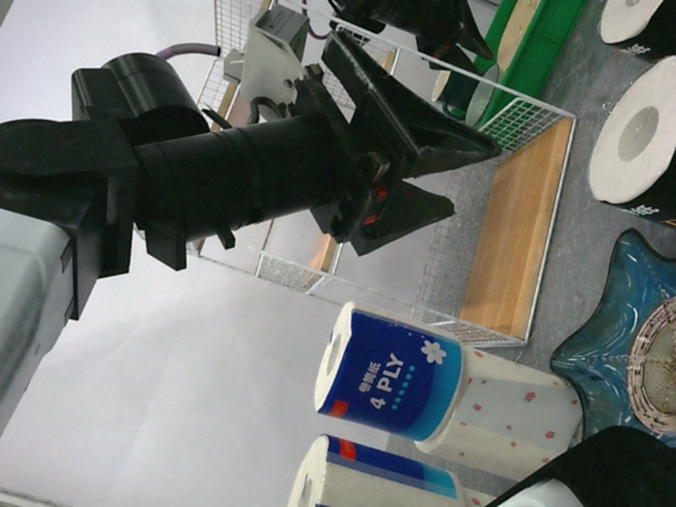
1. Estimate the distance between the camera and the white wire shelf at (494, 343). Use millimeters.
700 mm.
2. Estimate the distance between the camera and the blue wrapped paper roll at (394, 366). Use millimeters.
477 mm.
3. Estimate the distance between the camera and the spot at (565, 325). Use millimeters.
568 mm.
